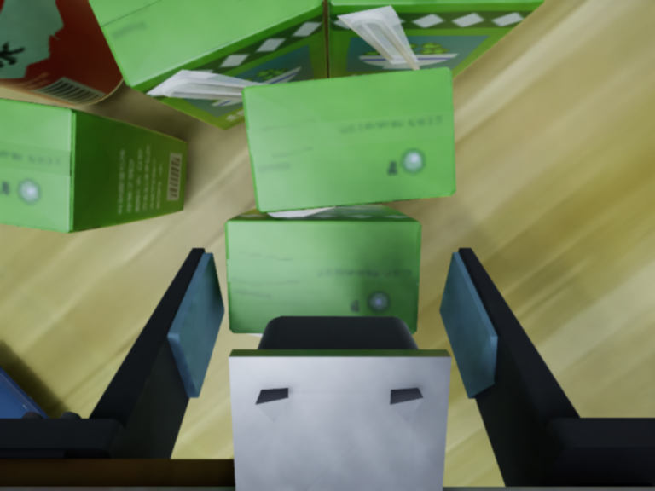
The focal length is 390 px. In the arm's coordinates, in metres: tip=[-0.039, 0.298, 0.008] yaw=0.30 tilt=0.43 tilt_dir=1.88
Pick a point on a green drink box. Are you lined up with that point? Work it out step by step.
Green drink box: pixel (69, 149)
Where the gripper would land: (330, 242)
Offset right in the picture ~ -0.081 m
Offset up in the picture ~ 0.047 m
Picture right, in the arm's axes = (cos(yaw), sin(yaw)) = (cos(0.30), sin(0.30)) = (0.955, 0.296)
Picture up, in the arm's axes = (-sin(yaw), cos(yaw)) = (-0.296, 0.955)
Move = offset right * picture right + offset up * picture up = -0.081 * (0.955, 0.296) + 0.047 * (-0.296, 0.955) = (-0.091, 0.021) m
Goal = tip + move = (-0.039, 0.298) + (-0.091, 0.021) = (-0.130, 0.319) m
Distance to move = sqrt((-0.091)**2 + 0.021**2) = 0.093 m
Lined up (within 0.02 m)? 0.093 >= 0.02, so no
